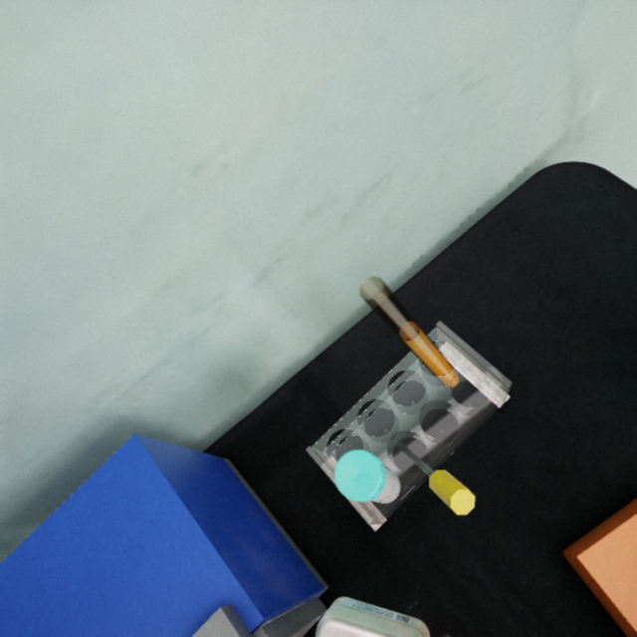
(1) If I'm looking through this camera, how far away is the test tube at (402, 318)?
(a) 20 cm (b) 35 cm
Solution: b
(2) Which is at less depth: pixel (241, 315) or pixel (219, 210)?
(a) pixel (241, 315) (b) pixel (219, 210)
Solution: b
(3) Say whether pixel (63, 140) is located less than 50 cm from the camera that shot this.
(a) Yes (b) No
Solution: a
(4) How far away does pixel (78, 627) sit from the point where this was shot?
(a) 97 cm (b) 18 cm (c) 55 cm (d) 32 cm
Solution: d
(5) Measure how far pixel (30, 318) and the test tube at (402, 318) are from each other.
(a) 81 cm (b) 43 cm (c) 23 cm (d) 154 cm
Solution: c
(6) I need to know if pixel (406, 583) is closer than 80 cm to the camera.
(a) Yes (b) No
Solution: a
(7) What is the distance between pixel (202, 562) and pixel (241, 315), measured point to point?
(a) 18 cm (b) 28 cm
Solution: a
